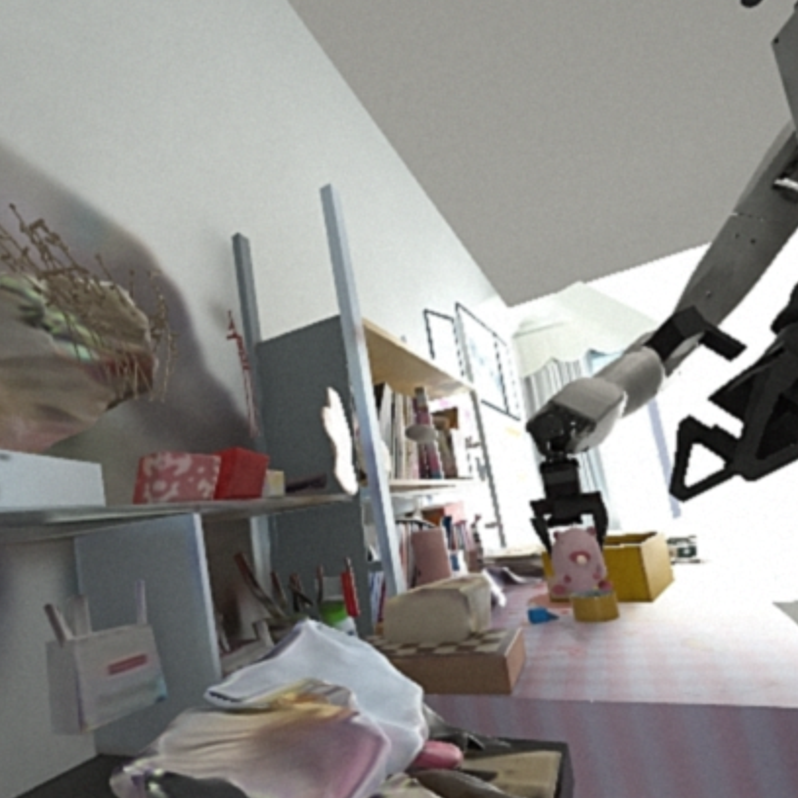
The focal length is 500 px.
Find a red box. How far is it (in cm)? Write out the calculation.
Position in the image: (245, 478)
Endpoints: (240, 447), (242, 498)
Span in the image = √((242 − 240)² + (498 − 447)²) = 51 px
True span ≈ 7.2 cm
Distance = focal length × true span ÷ span in the image = 500 × 7.2 ÷ 51 = 70.6 cm
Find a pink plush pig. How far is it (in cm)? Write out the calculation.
Position in the image: (574, 552)
Endpoints: (576, 524), (582, 592)
Span in the image = √((582 − 576)² + (592 − 524)²) = 68 px
True span ≈ 9.7 cm
Distance = focal length × true span ÷ span in the image = 500 × 9.7 ÷ 68 = 71.3 cm
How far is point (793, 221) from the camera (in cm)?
91.4
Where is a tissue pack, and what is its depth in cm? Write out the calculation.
Position in the image: (437, 609)
Endpoints: (383, 610), (490, 606)
Span in the image = √((490 − 383)² + (610 − 606)²) = 107 px
True span ≈ 17.3 cm
Distance = focal length × true span ÷ span in the image = 500 × 17.3 ÷ 107 = 80.8 cm
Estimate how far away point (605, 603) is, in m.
0.938
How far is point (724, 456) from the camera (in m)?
0.441
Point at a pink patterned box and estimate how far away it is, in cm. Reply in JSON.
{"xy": [171, 476], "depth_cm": 61.6}
